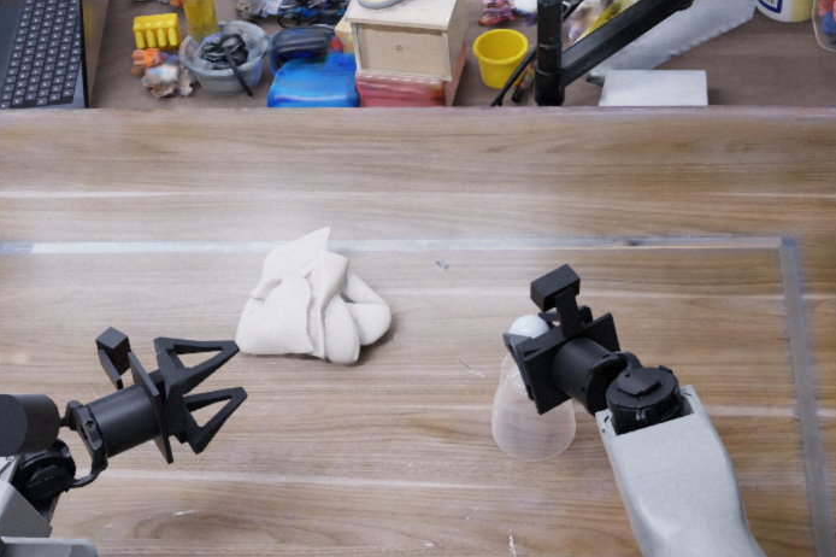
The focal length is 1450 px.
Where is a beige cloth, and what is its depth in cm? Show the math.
Pixel: (294, 312)
Edges: (248, 353), (355, 274)
Size in the image = sqrt((355 - 248)^2 + (353 - 274)^2) = 133 px
Actual size ≈ 15.6 cm
Distance from the camera = focal length * actual size / size in the image = 1450 * 15.6 / 133 = 170.1 cm
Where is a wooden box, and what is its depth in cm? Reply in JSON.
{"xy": [394, 39], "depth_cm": 202.8}
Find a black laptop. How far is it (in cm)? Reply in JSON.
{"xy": [9, 44], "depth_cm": 229.7}
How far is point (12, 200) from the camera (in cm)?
193.9
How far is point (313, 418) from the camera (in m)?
1.646
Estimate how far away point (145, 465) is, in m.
1.620
